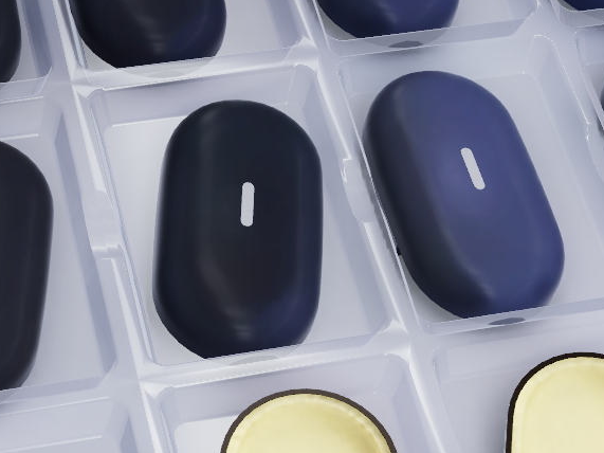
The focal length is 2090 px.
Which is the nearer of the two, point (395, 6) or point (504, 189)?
point (504, 189)

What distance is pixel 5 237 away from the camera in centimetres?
55.1

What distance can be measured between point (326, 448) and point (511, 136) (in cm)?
11.3

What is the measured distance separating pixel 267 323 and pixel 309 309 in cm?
1.4

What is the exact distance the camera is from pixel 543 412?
0.543 meters

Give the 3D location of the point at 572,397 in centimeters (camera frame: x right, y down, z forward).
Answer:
(7.1, 4.5, 54.6)

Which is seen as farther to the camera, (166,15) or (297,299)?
(166,15)

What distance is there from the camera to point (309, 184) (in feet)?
1.882

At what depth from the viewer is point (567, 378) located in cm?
54.6

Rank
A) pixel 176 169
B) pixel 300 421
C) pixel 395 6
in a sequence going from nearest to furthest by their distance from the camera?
pixel 300 421, pixel 176 169, pixel 395 6

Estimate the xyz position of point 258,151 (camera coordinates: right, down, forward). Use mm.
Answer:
(-12, -20, 574)

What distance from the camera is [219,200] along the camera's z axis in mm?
562

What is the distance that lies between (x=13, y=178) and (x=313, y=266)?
3.32 inches

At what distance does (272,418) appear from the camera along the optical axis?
0.530m

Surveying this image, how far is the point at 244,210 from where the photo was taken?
1.841ft

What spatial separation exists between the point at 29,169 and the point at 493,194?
12.7cm

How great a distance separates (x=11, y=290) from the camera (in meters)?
0.542
